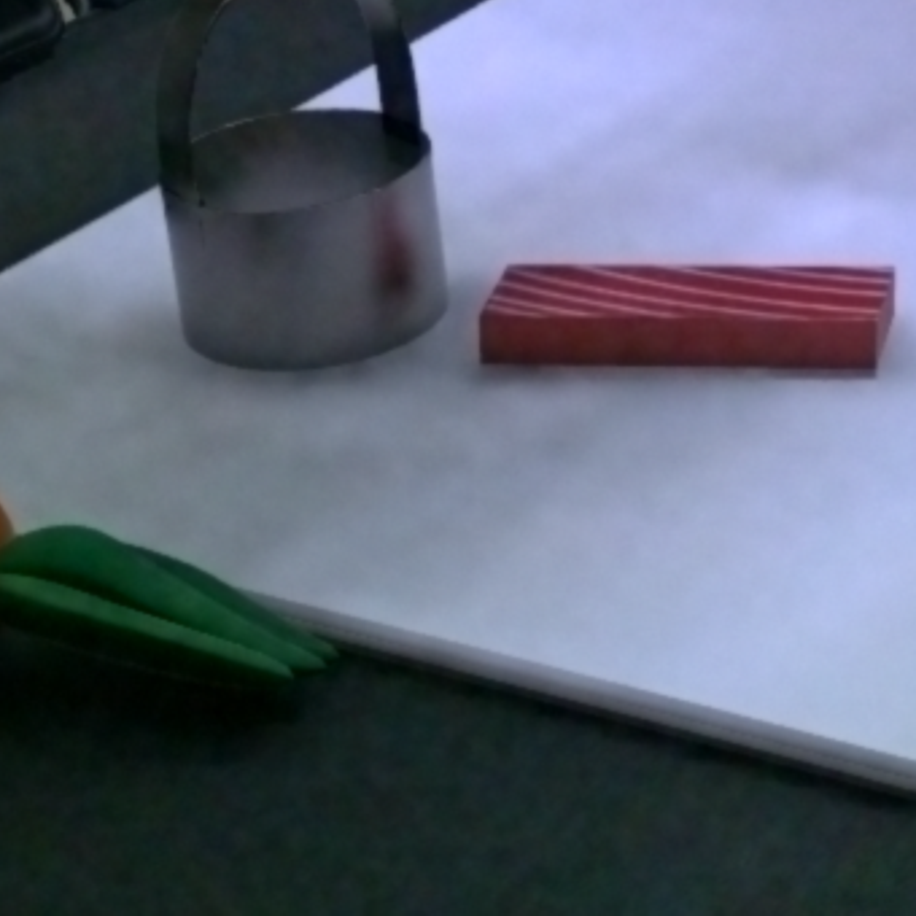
- Camera distance of the red salmon slice? Roughly is fine.
- 60cm.
- Give me a length estimate for the red salmon slice. Roughly is fine.
- 8cm.
